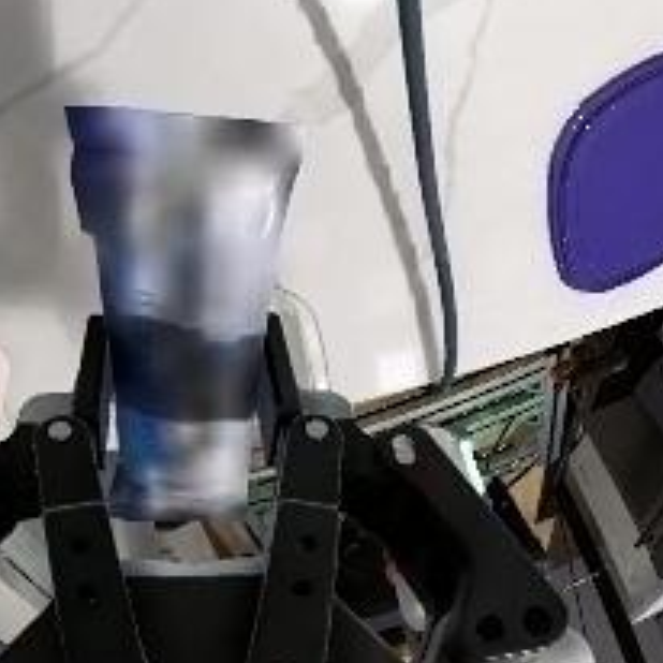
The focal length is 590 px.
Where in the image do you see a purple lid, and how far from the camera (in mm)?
(625, 188), 365 mm

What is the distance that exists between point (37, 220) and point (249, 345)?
0.206 m

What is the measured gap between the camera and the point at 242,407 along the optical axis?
0.154 meters

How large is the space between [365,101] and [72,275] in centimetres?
18.9

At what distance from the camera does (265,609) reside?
0.089 meters

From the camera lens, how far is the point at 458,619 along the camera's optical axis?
9.8 centimetres

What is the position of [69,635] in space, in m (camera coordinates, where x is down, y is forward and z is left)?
(0.049, 0.077, 0.037)

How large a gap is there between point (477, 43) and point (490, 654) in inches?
10.91

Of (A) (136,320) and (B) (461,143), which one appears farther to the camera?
(B) (461,143)

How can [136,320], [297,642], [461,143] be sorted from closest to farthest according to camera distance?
[297,642]
[136,320]
[461,143]

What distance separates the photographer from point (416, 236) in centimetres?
35.1

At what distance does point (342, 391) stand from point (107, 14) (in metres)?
0.299

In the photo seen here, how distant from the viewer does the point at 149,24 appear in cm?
22.9

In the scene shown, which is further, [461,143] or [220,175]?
[461,143]

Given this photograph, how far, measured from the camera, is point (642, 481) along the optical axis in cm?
153.4

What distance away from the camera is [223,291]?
124 mm

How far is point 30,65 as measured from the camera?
0.225m

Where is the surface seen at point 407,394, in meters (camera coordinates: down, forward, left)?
(0.081, 0.757, -0.099)
